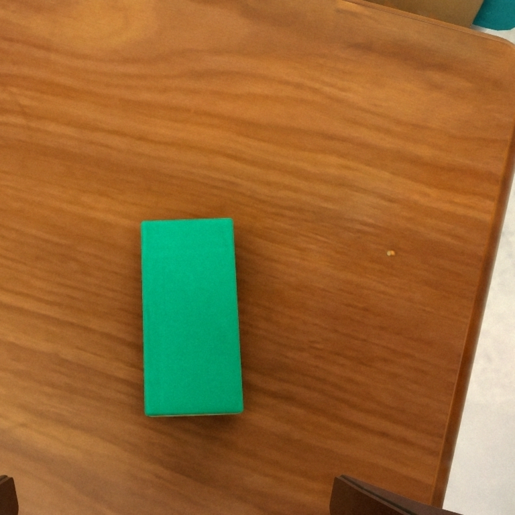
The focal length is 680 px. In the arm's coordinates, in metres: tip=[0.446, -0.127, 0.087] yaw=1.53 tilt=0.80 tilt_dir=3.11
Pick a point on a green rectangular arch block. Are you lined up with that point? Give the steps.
Green rectangular arch block: at (182, 355)
Going straight down, the gripper lands at: (177, 470)
Gap right in the image ≈ 0.003 m
Gap up in the image ≈ 0.035 m
Image right, in the arm's axes = (cos(yaw), sin(yaw)) = (cos(1.53), sin(1.53)) = (0.041, 0.999)
Image up, in the arm's axes = (-sin(yaw), cos(yaw)) = (-0.999, 0.041)
Move = gap right · image right + gap up · image up = 0.003 · (0.041, 0.999) + 0.035 · (-0.999, 0.041) = (-0.035, 0.004) m
New position = tip + move = (0.446, -0.127) + (-0.035, 0.004) = (0.411, -0.123) m
Distance to move = √((-0.035)² + 0.004²) = 0.035 m
Lined up (within 0.02 m)? 0.035 ≥ 0.02, so no
